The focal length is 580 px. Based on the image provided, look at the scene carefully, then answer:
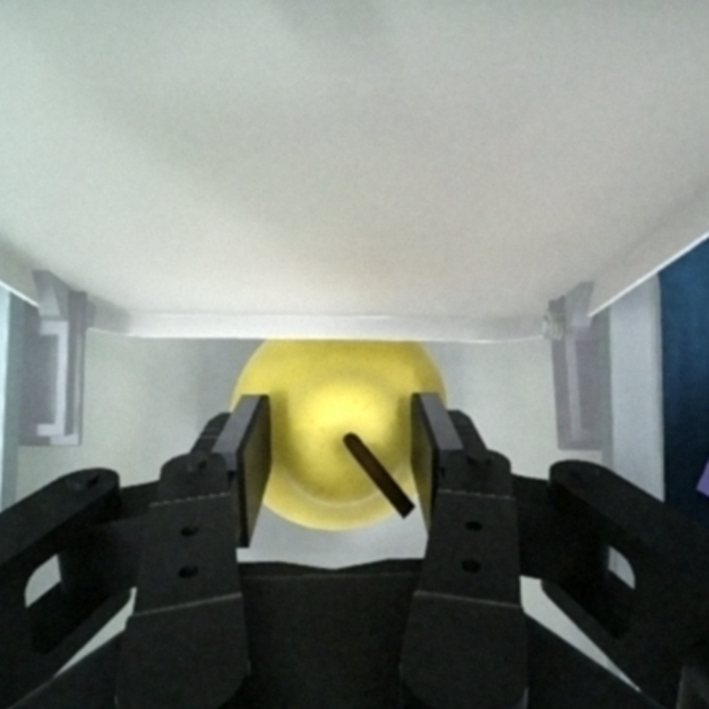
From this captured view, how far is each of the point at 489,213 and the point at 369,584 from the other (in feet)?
0.19

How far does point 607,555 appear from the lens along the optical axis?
106 mm

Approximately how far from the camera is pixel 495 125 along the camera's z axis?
67mm

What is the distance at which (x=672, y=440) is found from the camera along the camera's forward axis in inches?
11.41

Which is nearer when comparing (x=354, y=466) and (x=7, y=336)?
(x=7, y=336)

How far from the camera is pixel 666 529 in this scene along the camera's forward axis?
9.0 centimetres

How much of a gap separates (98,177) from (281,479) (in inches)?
3.91

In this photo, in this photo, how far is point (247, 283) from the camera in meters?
0.12

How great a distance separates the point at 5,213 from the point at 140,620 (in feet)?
0.22

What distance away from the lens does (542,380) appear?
0.596ft

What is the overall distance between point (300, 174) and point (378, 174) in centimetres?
1.1

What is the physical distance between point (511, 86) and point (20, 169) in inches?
2.55

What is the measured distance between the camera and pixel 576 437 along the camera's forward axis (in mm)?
126

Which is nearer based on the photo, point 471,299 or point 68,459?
point 471,299

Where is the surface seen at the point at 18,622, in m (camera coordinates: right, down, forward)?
(-0.049, 0.039, 0.089)

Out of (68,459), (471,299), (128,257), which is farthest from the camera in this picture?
(68,459)

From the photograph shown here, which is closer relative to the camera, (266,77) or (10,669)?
(266,77)

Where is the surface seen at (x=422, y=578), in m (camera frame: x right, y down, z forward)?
(0.008, 0.027, 0.073)

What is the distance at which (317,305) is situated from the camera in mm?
137

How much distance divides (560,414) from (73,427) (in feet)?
0.35

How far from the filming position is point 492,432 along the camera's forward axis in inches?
9.19

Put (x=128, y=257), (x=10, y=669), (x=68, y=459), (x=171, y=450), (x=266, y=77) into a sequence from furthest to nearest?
(x=171, y=450) > (x=68, y=459) > (x=128, y=257) > (x=10, y=669) > (x=266, y=77)

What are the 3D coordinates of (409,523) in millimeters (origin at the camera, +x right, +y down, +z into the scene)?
(27, 80, 284)
